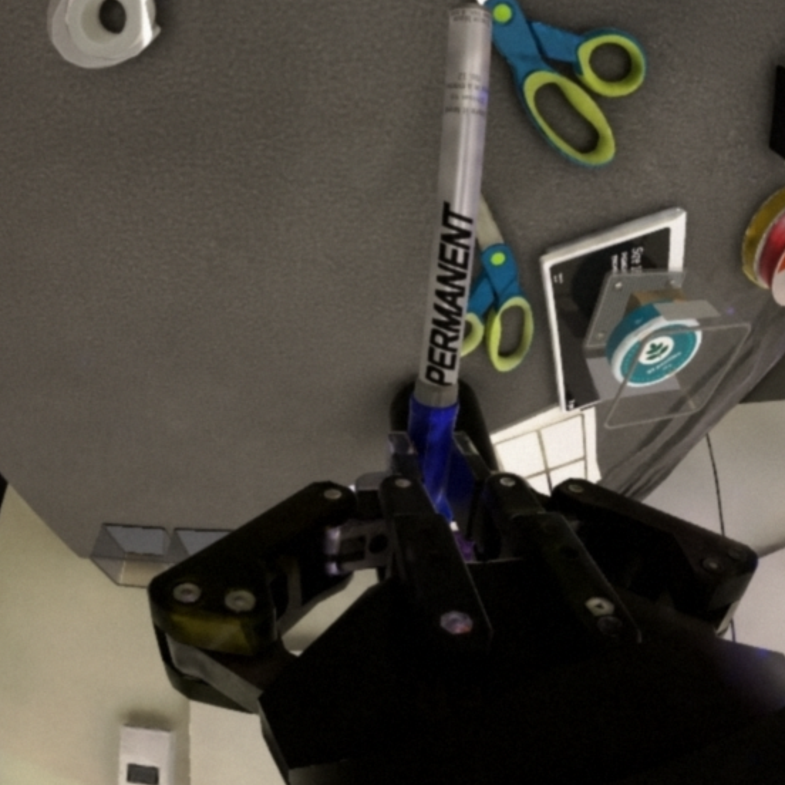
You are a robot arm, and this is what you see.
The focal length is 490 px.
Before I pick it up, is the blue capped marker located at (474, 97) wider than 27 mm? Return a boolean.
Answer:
False
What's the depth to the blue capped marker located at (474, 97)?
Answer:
I'd estimate 11.9 cm.
